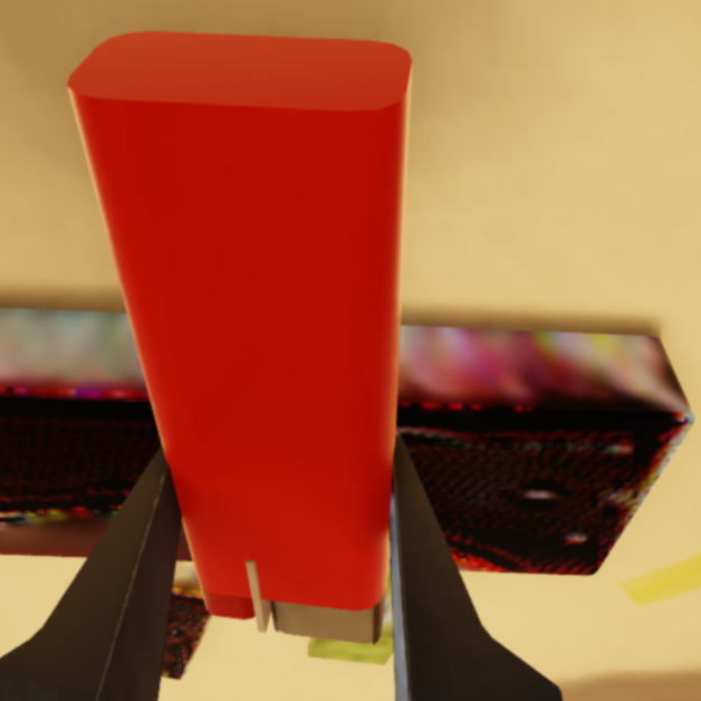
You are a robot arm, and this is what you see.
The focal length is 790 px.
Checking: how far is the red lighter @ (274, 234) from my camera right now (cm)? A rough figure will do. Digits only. 6
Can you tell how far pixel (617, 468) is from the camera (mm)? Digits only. 144
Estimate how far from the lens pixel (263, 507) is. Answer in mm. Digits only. 87
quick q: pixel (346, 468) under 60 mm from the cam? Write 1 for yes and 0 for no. 0
